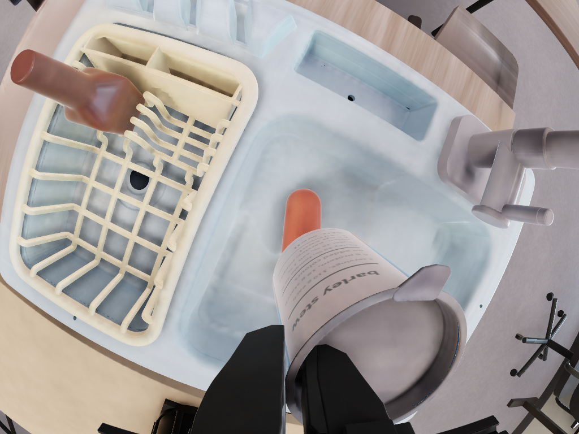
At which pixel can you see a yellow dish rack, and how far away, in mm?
(215,86), 171 mm

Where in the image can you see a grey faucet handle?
(540, 217)

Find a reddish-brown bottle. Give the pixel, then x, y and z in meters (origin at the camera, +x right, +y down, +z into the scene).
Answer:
(60, 83), at (-0.096, -0.056, 0.081)

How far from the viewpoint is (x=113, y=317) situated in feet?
0.52

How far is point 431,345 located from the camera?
9.0 centimetres

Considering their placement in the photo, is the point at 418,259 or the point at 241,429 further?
the point at 418,259

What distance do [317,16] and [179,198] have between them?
160mm

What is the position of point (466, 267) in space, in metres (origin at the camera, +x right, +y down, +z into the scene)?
(0.154, 0.043, 0.208)

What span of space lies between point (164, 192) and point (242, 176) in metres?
0.07

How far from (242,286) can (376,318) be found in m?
0.15

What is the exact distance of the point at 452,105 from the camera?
0.533 ft

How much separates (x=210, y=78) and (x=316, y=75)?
0.250 ft

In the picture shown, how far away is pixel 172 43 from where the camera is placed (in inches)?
4.95

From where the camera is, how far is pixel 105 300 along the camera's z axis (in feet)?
0.56

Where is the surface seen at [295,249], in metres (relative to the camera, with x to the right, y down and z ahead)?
(0.003, 0.016, 0.137)

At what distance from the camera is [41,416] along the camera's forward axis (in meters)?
0.27

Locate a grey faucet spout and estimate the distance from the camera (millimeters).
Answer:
[536, 147], 102 millimeters

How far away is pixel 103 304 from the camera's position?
164 millimetres

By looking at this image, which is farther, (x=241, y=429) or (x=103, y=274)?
(x=103, y=274)

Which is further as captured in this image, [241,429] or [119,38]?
[119,38]

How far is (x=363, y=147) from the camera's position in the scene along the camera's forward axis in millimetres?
164
